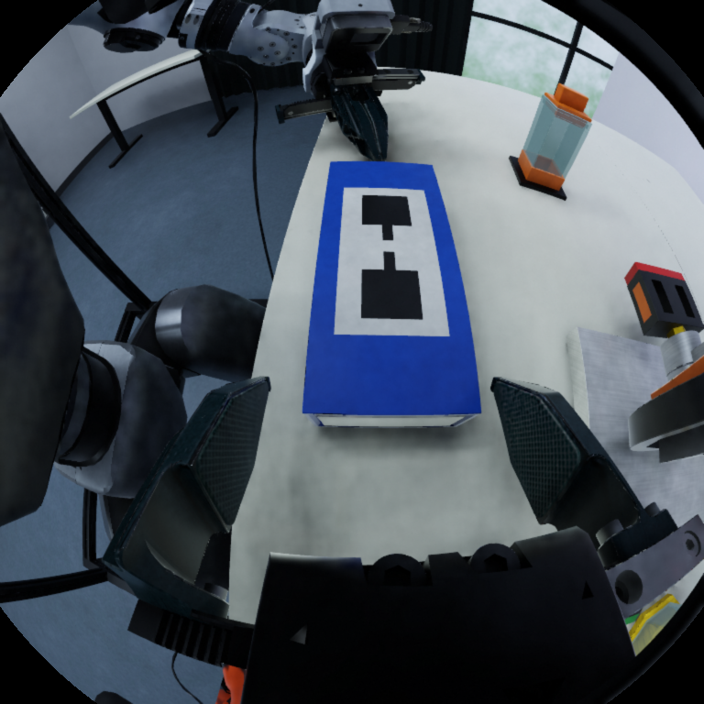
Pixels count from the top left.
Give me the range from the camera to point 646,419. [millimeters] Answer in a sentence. The camera is 65 millimeters from point 646,419.
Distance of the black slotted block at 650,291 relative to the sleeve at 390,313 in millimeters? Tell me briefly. Roughly 144 millimeters in a straight line.
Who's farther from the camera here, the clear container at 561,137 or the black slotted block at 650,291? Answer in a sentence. The clear container is the more distant one.
